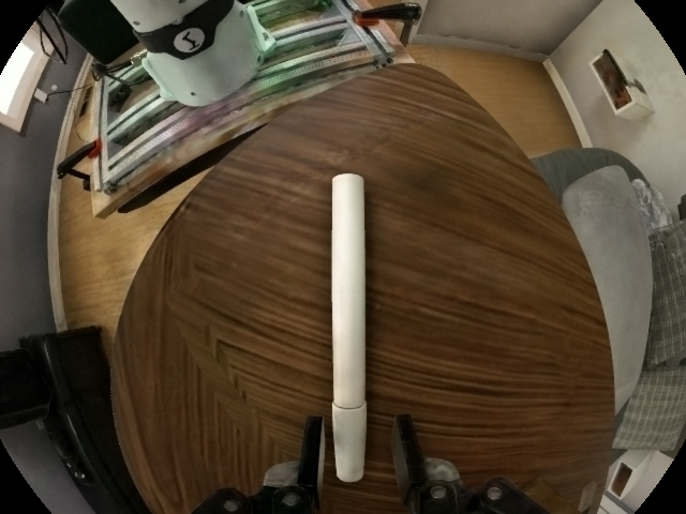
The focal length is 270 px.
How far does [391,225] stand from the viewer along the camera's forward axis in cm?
12.4

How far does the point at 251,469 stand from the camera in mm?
112

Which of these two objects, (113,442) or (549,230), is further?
(113,442)

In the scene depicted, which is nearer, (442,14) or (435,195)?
(435,195)

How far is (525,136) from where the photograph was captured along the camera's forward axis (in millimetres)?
1142

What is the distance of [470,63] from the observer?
116.0 centimetres

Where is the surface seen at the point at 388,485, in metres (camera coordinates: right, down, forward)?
(0.026, 0.131, 0.112)

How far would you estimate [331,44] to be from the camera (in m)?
0.332

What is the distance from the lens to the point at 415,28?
40.12 inches

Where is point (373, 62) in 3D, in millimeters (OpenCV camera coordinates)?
(46, -294, 328)

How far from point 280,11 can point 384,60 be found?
0.753 ft

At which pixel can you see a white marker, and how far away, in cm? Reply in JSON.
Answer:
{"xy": [342, 240], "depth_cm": 10.9}

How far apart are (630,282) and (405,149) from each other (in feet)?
1.971

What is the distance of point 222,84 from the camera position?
0.868 feet

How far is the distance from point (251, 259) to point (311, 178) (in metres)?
0.048

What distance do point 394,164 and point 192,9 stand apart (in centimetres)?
25.7

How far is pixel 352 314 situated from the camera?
10.6 centimetres
